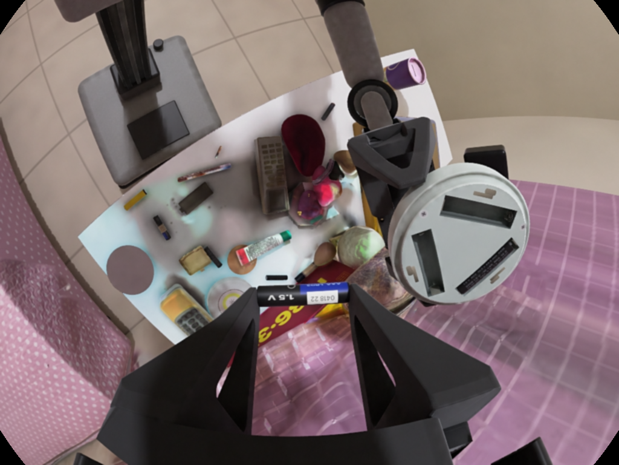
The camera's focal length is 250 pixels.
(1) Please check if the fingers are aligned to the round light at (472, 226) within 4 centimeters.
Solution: No
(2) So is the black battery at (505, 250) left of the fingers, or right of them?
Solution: Pretty sure it's right.
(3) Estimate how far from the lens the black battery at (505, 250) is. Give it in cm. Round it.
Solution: That's 12 centimeters.
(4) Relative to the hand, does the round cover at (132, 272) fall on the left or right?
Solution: Left for the round cover at (132, 272).
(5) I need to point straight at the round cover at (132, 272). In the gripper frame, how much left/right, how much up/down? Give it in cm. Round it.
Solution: You'd move 28 centimeters to the left and 14 centimeters down.
